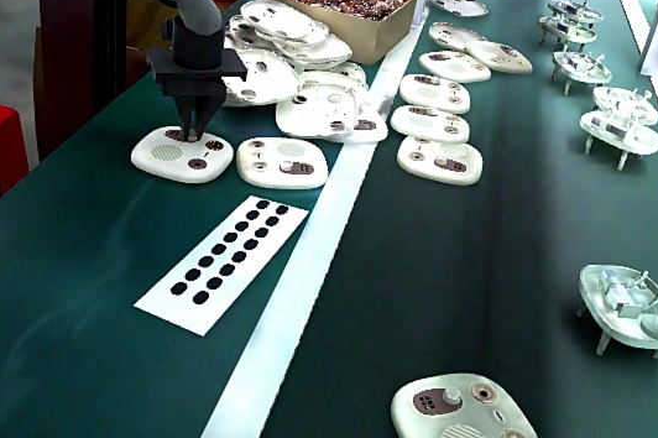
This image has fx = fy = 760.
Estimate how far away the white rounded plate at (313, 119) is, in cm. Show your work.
Physical size ~ 10.7 cm
Edges: (276, 110), (358, 110)
Size in the image = 358 - 276 = 82 px
Distance from the camera = focal length * physical size / size in the image = 760 * 10.7 / 82 = 99.2 cm
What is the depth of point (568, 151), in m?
1.03
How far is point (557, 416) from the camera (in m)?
0.61
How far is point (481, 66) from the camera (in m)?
1.24
